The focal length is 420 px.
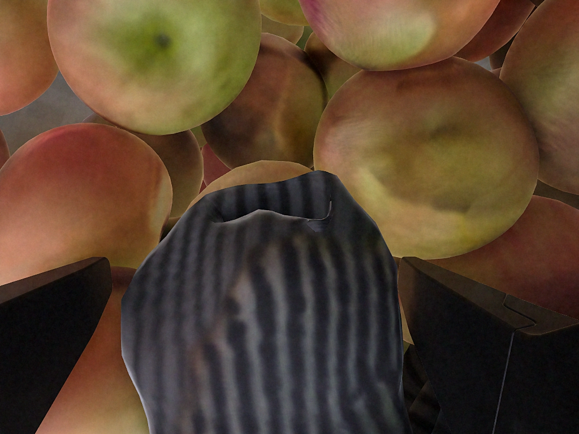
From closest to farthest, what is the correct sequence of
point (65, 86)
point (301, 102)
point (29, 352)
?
point (29, 352)
point (301, 102)
point (65, 86)

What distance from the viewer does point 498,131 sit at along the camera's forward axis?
135mm

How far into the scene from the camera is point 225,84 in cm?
15.0

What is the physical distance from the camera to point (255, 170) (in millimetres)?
134

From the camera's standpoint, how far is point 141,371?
105mm

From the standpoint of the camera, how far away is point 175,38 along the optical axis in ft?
0.453

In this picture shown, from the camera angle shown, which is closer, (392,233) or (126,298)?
(126,298)

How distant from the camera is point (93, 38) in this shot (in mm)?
129

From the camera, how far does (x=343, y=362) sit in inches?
3.84

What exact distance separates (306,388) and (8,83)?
15.3cm

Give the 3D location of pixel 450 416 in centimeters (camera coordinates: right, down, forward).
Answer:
(3.4, 4.2, 8.8)

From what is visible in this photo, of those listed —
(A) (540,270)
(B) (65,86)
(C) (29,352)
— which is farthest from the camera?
(B) (65,86)

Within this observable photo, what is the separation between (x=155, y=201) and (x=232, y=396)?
9.0cm

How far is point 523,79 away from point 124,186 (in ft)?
0.471

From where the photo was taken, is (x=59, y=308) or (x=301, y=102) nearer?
(x=59, y=308)

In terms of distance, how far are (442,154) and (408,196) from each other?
0.018m

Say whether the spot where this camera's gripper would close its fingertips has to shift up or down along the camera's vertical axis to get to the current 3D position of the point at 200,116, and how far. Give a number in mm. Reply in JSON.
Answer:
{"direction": "up", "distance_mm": 55}

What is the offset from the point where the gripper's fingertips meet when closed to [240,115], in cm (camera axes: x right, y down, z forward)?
(-1.3, -6.4, 7.6)

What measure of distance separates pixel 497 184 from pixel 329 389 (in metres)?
0.085

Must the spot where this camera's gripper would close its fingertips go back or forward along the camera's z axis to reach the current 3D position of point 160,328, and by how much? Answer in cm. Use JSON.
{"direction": "back", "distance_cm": 1.7}

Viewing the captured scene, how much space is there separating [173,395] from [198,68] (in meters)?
0.101

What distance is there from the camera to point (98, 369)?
4.52 inches

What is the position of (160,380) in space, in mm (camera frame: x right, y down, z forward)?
(-32, 40, 103)

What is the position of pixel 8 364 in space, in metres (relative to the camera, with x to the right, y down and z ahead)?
(-0.054, 0.028, 0.080)

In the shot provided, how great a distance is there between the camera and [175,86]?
141mm

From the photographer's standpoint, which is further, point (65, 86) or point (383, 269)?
point (65, 86)

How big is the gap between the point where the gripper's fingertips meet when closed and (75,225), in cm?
6.5
